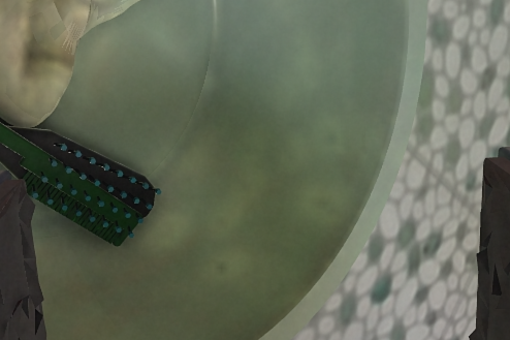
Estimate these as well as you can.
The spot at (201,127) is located 423 millimeters from the end effector's fingertips.
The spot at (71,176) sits 436 millimeters from the camera.
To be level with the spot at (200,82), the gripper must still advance 426 millimeters.
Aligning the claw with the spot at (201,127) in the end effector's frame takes 27 millimeters to the left and 59 millimeters down.
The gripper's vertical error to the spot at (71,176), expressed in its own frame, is 72 millimeters down.
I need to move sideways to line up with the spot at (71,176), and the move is 97 millimeters to the left.
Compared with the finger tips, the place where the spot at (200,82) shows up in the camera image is higher.
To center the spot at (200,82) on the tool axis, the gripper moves 28 millimeters to the left and 30 millimeters down.
